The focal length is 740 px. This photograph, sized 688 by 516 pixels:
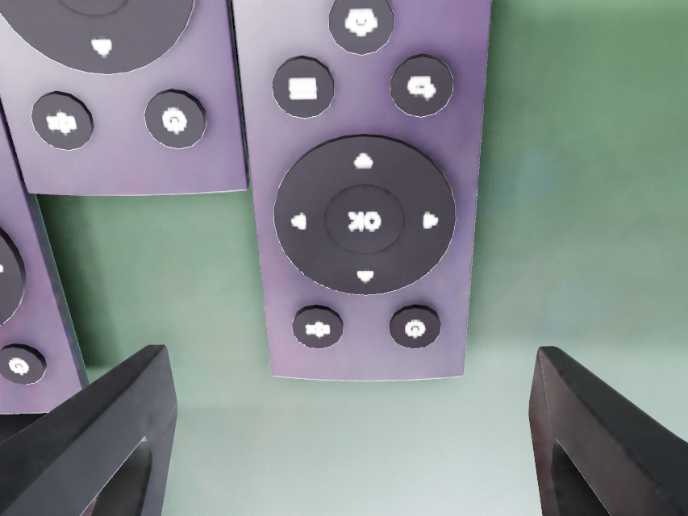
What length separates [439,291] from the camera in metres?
0.149

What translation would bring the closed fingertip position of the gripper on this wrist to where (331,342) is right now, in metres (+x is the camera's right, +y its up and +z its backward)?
(-0.004, 0.001, -0.038)

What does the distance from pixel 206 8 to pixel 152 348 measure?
5.6cm

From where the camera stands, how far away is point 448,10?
0.120 m

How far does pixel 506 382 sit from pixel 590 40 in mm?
85

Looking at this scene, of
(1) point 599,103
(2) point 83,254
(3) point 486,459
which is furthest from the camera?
(3) point 486,459

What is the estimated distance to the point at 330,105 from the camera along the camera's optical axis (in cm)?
12.9

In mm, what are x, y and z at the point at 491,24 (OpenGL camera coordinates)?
(27, 43, -136)

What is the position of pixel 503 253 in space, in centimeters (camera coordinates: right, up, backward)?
(3.5, 0.1, -16.2)

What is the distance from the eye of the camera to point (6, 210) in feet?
0.470

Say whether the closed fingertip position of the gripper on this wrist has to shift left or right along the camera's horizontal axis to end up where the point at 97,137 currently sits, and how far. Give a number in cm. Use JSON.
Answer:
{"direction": "left", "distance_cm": 4.6}

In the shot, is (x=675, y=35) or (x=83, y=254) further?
(x=83, y=254)

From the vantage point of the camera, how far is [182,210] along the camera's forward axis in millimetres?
159

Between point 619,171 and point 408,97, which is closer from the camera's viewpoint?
point 408,97

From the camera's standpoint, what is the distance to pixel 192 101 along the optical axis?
0.128 metres

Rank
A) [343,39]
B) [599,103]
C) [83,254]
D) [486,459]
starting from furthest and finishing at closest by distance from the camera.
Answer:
1. [486,459]
2. [83,254]
3. [599,103]
4. [343,39]

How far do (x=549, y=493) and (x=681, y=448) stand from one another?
3.2 cm

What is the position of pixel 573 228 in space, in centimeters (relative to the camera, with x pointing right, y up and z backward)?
(4.9, 0.6, -15.8)

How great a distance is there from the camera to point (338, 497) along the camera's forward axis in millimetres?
206

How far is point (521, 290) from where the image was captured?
0.167 m

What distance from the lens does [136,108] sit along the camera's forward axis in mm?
130

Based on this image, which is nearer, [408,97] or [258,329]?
[408,97]

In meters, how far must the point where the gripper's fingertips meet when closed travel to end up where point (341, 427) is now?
0.080

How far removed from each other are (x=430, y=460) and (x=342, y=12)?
12.5 cm

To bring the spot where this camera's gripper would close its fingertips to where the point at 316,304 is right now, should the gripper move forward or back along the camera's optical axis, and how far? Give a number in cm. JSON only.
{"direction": "forward", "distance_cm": 3.5}

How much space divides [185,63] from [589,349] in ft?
0.372
